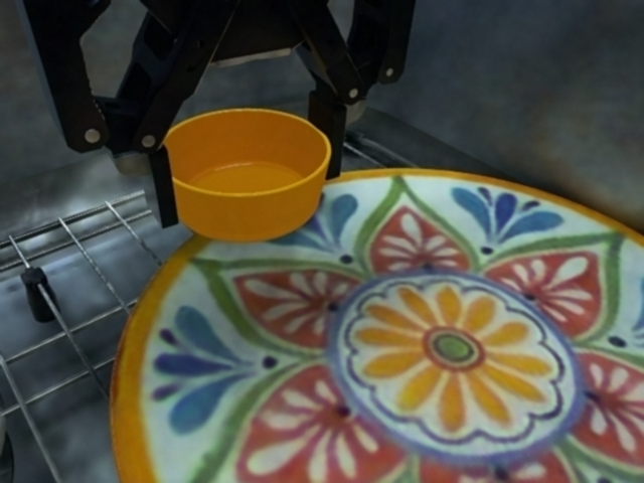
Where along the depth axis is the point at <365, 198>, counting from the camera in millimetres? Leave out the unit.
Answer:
307
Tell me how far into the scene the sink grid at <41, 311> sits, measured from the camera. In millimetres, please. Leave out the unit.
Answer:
279
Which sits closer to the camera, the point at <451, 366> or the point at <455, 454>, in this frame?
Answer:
point at <455, 454>
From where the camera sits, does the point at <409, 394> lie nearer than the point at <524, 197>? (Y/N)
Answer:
Y.
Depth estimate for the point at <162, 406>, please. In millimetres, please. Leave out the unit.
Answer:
198
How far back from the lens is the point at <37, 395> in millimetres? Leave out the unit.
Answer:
221
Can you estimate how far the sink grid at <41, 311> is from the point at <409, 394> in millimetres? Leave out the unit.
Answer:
187
